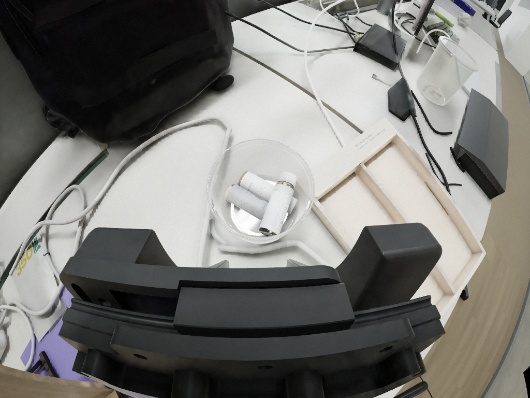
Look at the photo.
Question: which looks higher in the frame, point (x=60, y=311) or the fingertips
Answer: The fingertips.

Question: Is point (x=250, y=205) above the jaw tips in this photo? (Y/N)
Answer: Y.

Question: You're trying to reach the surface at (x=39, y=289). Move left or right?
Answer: Left.

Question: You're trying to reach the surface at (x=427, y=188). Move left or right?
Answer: Right.

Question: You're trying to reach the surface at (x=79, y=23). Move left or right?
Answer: Left.

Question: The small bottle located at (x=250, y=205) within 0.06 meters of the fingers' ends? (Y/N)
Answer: N.

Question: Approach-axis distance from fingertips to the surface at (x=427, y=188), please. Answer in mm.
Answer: 146 millimeters.

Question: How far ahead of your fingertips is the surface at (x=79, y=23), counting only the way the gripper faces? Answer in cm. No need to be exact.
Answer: 16 centimeters.

